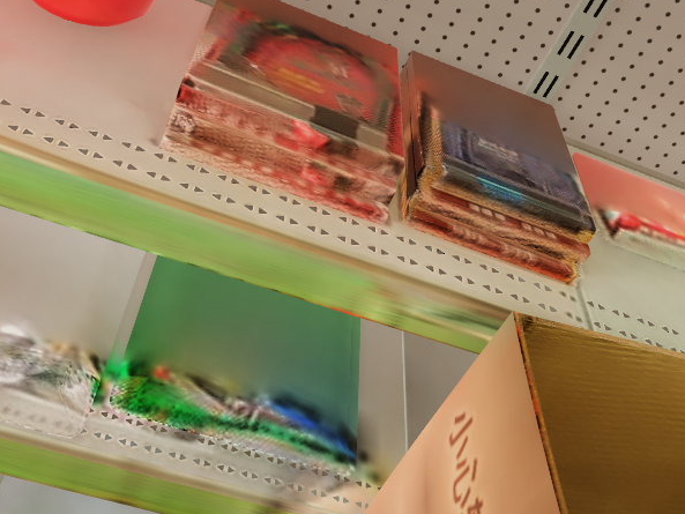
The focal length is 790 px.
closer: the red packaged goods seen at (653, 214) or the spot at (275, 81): The spot at (275, 81)
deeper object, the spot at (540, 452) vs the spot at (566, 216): The spot at (566, 216)
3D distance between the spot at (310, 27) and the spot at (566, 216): 30.2 centimeters
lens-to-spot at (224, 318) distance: 91.2 centimeters
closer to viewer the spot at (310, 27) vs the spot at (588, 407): The spot at (588, 407)
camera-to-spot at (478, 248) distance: 66.4 centimeters
